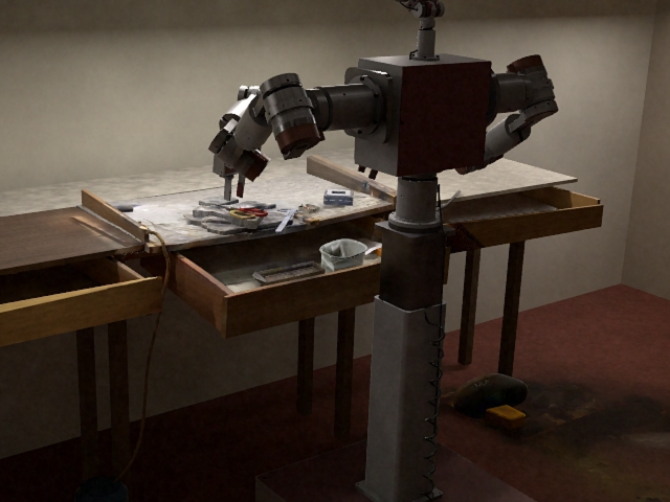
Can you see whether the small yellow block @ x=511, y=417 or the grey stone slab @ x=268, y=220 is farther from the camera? The more distant is the small yellow block.
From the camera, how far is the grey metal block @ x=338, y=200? I'd estimate 10.5 feet.
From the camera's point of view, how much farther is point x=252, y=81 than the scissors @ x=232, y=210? Close to 2.5 feet.
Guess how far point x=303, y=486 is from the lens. Approximately 9.1 feet.
